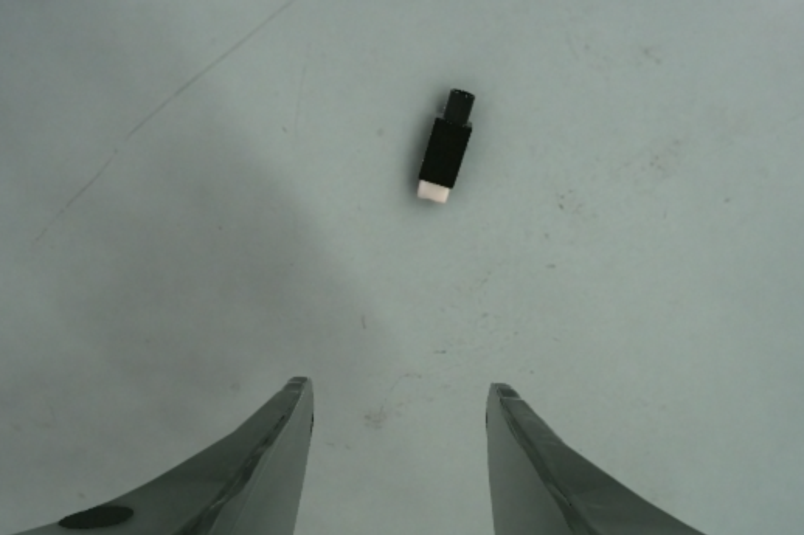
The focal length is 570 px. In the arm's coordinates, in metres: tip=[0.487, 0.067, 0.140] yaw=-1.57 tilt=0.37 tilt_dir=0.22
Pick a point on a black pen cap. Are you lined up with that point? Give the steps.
Black pen cap: at (453, 151)
Spot straight below the gripper: (428, 222)
Offset right in the picture ≈ 0.008 m
Offset up in the picture ≈ 0.033 m
Picture right, in the arm's axes = (cos(yaw), sin(yaw)) = (cos(-1.57), sin(-1.57)) = (0.001, -1.000)
Picture up, in the arm's axes = (-sin(yaw), cos(yaw)) = (1.000, 0.001)
Move = offset right × picture right + offset up × picture up = 0.008 × (0.001, -1.000) + 0.033 × (1.000, 0.001) = (0.033, -0.008) m
New position = tip + move = (0.487, 0.067) + (0.033, -0.008) = (0.520, 0.059) m
Distance to move = √(0.033² + (-0.008)²) = 0.034 m
Lined up (within 0.02 m)? 0.034 ≥ 0.02, so no
